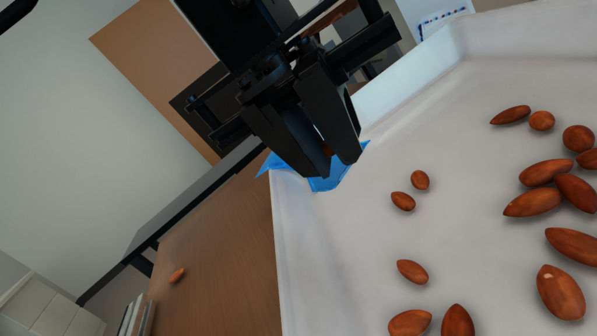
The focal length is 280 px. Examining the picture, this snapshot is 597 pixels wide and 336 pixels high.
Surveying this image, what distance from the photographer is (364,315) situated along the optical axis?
5.72 inches

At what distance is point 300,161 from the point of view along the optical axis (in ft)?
0.443

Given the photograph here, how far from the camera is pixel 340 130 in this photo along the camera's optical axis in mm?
122

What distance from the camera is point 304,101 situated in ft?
0.383

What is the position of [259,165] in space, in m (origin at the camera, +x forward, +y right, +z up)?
(0.470, -0.065, 0.004)

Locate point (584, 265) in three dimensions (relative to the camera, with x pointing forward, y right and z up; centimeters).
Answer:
(10.5, 10.7, -3.6)

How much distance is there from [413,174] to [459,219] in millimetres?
47

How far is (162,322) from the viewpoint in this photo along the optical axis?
27.5 centimetres

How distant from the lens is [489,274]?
123 millimetres

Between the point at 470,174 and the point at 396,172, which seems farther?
the point at 396,172

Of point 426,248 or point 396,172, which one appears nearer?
point 426,248

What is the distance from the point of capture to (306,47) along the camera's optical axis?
0.115 metres

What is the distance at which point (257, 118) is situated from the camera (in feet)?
0.412

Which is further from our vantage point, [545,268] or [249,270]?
[249,270]

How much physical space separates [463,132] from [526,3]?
106 millimetres

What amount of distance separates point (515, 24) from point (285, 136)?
224 millimetres

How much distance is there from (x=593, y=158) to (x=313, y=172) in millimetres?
124
